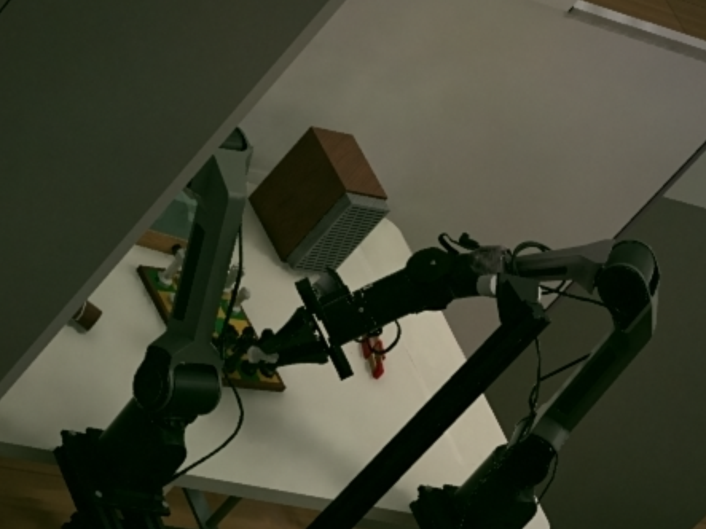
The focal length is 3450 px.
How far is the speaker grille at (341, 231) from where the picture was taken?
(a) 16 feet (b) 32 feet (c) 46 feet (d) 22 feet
a
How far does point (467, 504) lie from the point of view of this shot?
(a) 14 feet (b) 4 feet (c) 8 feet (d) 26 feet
a
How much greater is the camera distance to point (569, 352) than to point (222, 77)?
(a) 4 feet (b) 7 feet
b
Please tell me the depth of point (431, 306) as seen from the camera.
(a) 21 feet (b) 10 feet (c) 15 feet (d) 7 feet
c
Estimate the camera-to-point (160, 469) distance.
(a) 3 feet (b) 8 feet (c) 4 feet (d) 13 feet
d
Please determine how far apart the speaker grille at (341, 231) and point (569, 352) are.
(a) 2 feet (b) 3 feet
b
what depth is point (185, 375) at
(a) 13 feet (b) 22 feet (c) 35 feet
a
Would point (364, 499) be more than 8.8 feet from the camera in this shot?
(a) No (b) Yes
b
